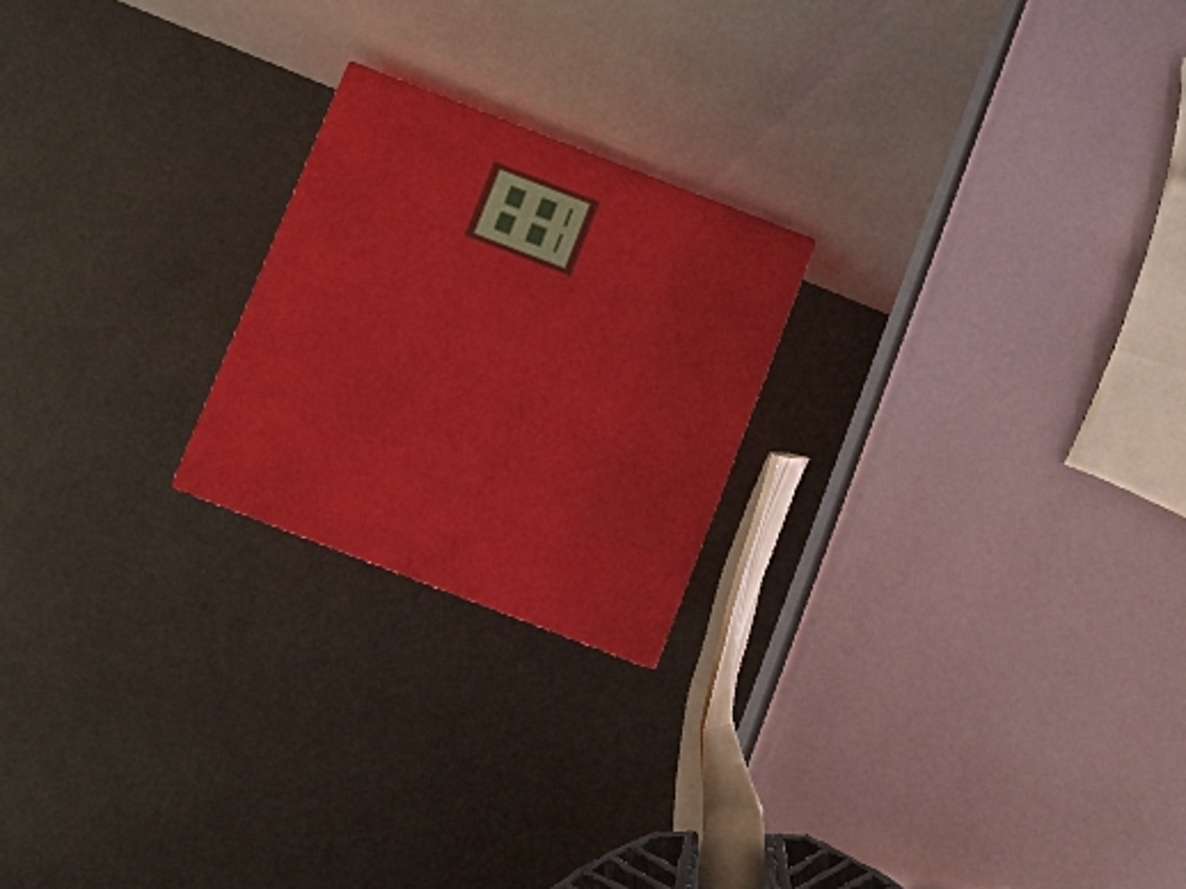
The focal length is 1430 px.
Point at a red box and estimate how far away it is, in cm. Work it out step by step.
Position in the image: (493, 282)
Opposite edges: (259, 272), (734, 455)
Span in the image = √((734 − 259)² + (455 − 272)²) = 509 px
True span ≈ 30.9 cm
Depth = focal length × true span ÷ span in the image = 1430 × 30.9 ÷ 509 = 86.8 cm
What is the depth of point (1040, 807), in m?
0.323
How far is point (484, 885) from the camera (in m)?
1.018
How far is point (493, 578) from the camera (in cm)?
85.5
